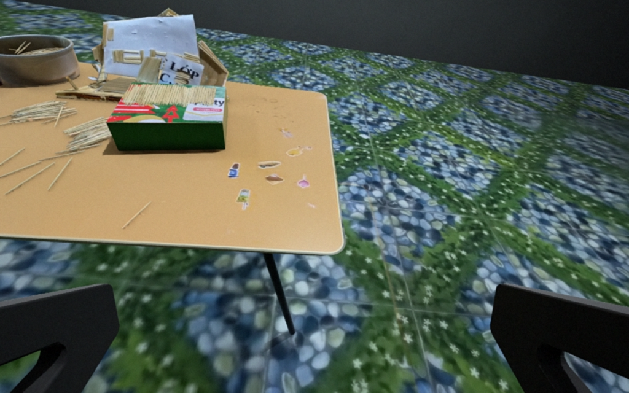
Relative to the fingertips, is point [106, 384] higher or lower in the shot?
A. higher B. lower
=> B. lower
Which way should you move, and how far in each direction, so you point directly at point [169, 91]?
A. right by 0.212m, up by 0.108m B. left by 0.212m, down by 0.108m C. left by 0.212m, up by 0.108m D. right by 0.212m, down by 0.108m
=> C. left by 0.212m, up by 0.108m
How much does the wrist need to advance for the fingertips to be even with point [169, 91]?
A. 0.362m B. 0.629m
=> A. 0.362m
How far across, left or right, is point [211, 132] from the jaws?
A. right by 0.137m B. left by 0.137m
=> B. left by 0.137m
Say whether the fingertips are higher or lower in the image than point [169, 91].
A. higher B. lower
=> B. lower
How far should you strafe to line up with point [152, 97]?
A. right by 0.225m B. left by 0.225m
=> B. left by 0.225m
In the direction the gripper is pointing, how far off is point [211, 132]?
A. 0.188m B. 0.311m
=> B. 0.311m
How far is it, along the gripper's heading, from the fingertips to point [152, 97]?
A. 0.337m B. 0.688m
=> A. 0.337m
